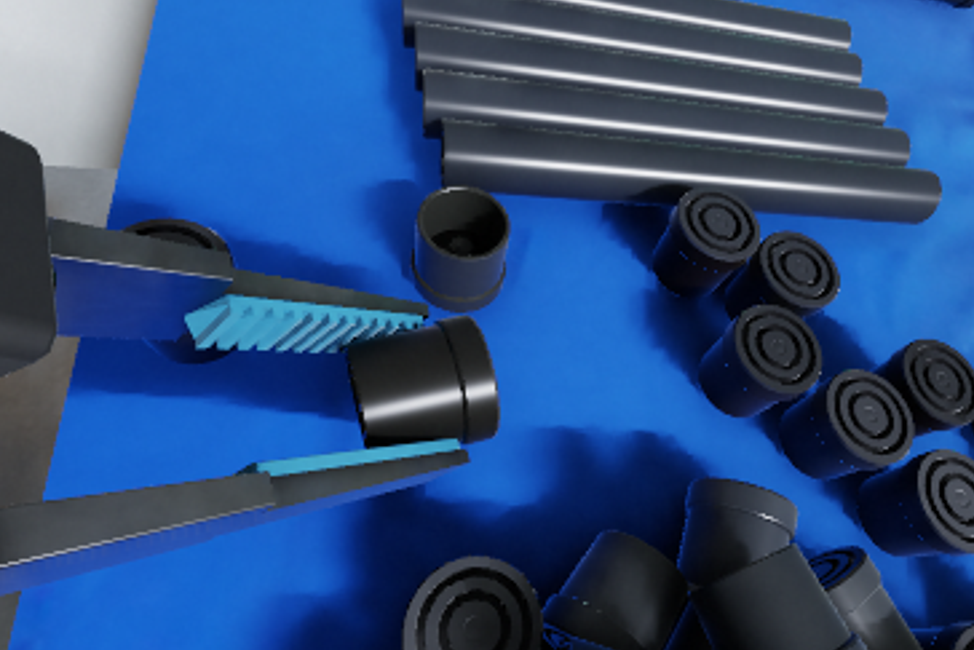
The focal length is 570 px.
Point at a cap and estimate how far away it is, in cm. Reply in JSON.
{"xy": [448, 359], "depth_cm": 13.2}
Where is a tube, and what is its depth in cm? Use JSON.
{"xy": [587, 177], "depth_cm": 21.5}
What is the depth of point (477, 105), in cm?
21.2
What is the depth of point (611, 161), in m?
0.215
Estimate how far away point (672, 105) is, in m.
0.235
